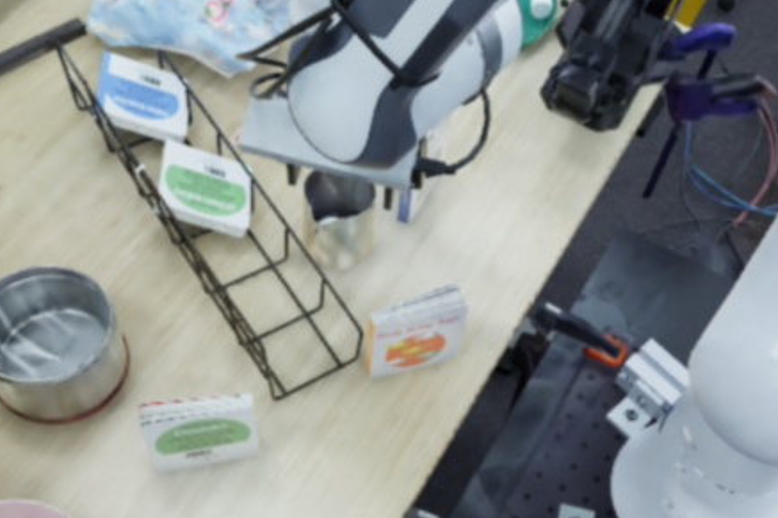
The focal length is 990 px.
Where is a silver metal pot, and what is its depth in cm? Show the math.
Location: (47, 353)
Edge pixels: (13, 272), (86, 417)
Apparent span = sqrt((86 - 13)^2 + (417 - 272)^2) = 162 px
Physical span ≈ 13.9 cm
Depth = focal length * physical span / apparent span = 990 * 13.9 / 162 = 84.9 cm
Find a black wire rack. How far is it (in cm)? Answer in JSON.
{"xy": [194, 266], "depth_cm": 92.5}
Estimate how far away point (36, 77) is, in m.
1.063
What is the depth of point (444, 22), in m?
0.539
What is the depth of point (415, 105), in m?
0.623
